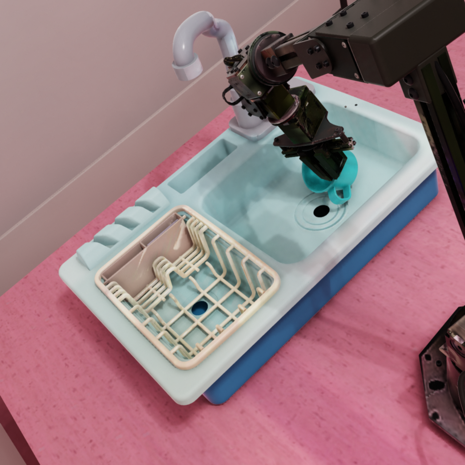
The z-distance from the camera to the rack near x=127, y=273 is 78 cm.
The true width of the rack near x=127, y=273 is 14 cm.
